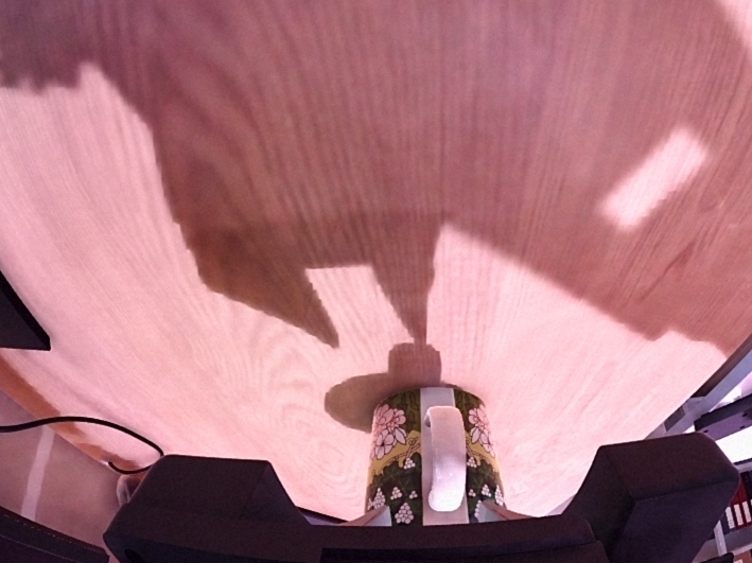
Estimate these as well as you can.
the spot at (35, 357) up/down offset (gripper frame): 4 cm up
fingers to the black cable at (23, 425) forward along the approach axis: 2 cm
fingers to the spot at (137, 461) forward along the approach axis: 15 cm
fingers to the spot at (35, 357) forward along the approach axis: 6 cm
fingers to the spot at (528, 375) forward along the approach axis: 8 cm
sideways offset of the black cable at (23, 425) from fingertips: 26 cm to the left
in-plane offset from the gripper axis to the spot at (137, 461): 31 cm to the left; 14 cm down
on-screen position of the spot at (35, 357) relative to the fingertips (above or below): above
